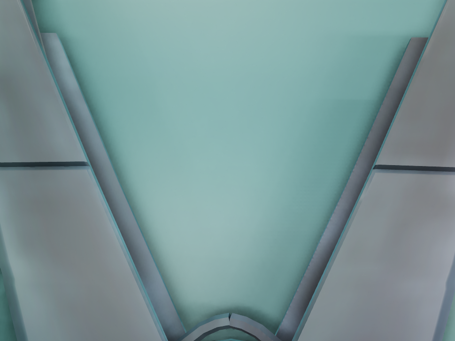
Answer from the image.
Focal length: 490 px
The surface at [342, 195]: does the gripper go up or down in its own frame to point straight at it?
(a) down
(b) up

(b)

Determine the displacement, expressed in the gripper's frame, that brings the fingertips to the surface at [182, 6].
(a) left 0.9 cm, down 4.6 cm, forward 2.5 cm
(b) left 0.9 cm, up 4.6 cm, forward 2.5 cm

(b)

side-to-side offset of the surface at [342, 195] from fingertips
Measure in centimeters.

right 2.0 cm

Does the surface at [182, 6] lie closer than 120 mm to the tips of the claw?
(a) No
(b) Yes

(b)

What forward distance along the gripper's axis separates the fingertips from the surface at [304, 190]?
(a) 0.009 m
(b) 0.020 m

(a)

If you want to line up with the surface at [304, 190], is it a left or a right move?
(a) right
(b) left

(a)

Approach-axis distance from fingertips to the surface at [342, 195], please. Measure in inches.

0.3 in

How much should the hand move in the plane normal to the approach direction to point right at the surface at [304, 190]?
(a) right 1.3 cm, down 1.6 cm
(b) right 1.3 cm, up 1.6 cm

(b)

